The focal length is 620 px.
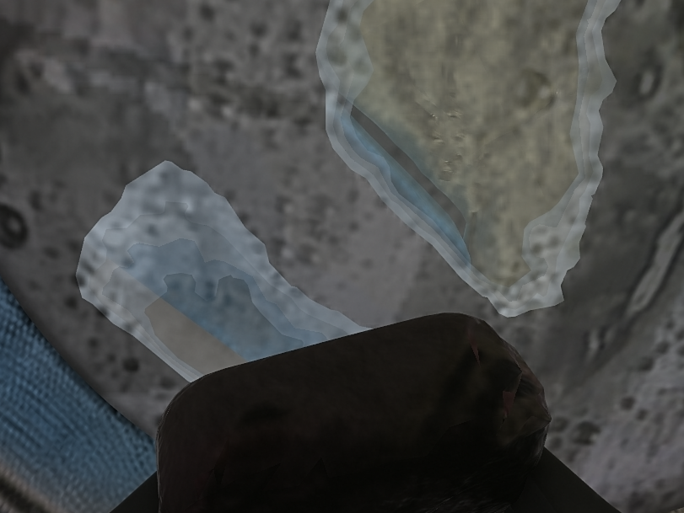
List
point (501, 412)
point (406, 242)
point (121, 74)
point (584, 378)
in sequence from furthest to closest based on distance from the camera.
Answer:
point (584, 378) > point (406, 242) > point (121, 74) > point (501, 412)

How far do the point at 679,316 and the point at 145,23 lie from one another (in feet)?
0.528

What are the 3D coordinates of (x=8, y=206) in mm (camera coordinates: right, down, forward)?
(-81, -12, 151)

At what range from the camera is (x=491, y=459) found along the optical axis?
7.8 cm

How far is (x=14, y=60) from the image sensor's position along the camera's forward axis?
0.447 ft

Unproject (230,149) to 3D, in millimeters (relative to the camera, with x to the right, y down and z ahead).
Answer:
(-27, -26, 148)

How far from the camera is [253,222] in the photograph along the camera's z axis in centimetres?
15.6

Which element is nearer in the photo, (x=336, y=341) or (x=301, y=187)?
(x=336, y=341)

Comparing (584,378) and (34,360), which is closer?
(34,360)

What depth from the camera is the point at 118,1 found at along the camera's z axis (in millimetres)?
132

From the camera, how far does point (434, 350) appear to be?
0.263ft

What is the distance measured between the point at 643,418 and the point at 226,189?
14.4cm

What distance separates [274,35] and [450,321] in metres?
0.084

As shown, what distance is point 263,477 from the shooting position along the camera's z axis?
0.249ft

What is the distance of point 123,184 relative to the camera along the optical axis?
5.91 inches

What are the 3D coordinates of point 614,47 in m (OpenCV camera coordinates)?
(0.064, -0.049, 0.141)

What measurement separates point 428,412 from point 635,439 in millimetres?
150

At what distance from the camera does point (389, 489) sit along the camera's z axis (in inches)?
3.04

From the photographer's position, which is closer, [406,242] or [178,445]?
[178,445]

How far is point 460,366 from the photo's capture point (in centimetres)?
7.9

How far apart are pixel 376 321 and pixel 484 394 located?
3.73 inches

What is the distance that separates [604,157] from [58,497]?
0.520 ft

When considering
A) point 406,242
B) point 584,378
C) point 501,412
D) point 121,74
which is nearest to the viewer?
point 501,412
